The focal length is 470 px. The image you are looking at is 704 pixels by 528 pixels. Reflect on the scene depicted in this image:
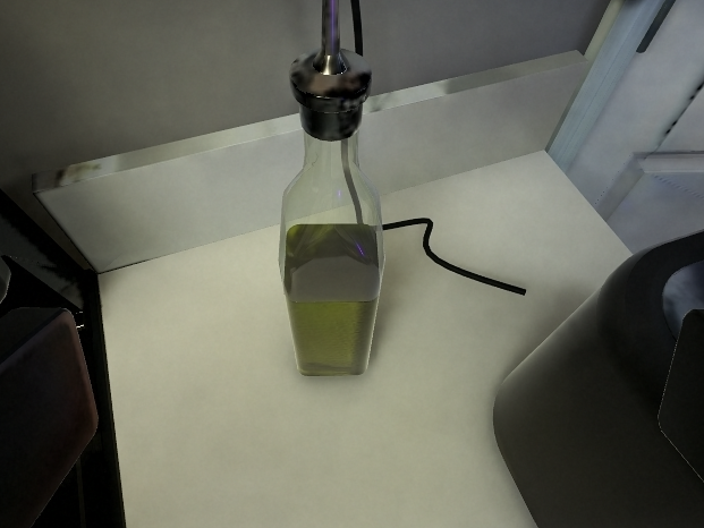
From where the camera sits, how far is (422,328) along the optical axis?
407 mm

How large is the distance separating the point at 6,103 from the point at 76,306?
6.19 inches

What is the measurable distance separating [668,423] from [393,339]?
332 millimetres

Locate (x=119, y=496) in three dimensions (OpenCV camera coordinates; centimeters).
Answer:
(-16.4, 16.5, 33.3)

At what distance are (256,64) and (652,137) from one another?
524 mm

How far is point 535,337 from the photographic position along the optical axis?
1.332 ft

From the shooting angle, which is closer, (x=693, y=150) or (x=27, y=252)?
(x=27, y=252)

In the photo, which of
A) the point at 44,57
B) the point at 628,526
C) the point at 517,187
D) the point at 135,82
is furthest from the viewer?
the point at 517,187

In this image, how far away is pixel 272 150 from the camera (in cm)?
38.3

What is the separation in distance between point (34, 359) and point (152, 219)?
1.196 feet

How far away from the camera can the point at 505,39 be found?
429 mm

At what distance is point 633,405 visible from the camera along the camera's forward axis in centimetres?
20.6

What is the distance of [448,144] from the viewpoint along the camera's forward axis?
46.1 cm

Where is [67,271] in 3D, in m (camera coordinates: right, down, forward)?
(-0.238, 0.006, 0.393)

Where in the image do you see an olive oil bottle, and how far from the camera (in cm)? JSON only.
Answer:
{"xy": [320, 222], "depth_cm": 22.4}

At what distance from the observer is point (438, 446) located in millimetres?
354

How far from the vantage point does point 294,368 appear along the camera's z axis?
38.3 cm
